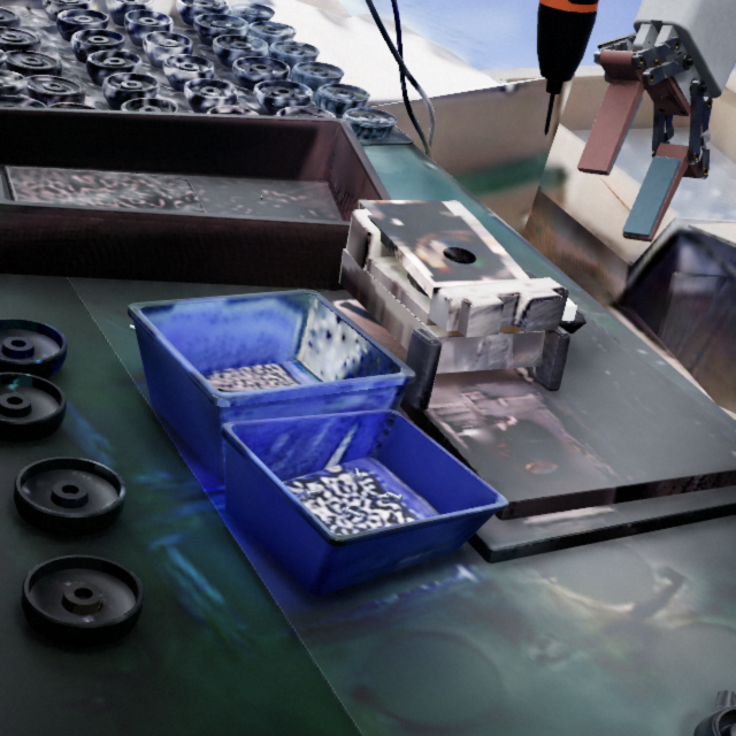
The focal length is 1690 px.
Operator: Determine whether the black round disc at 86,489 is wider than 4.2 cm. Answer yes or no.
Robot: Yes.
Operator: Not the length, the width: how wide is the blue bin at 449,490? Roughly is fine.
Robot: Approximately 16 cm.
